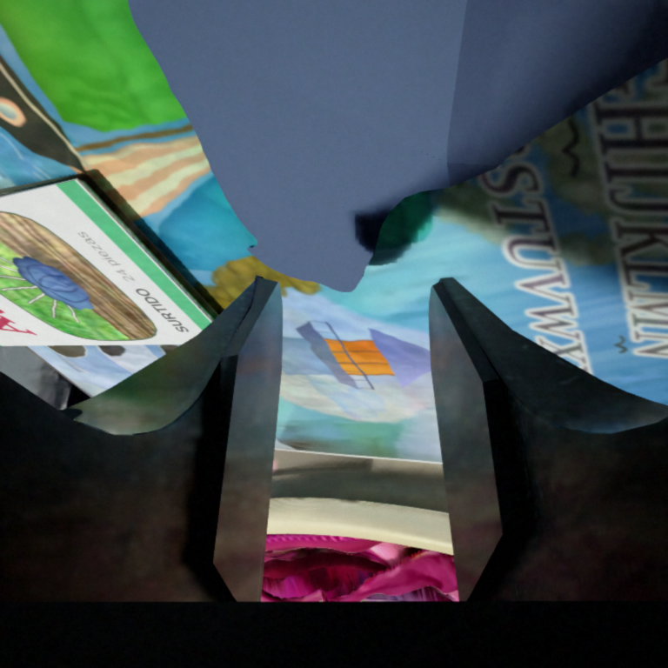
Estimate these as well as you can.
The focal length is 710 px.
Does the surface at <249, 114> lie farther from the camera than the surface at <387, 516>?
no
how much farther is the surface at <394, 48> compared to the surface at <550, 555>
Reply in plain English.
The surface at <394, 48> is more remote from the camera than the surface at <550, 555> by 3.8 cm.
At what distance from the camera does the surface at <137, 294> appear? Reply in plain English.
Looking through the camera, the surface at <137, 294> is about 25.2 cm away.
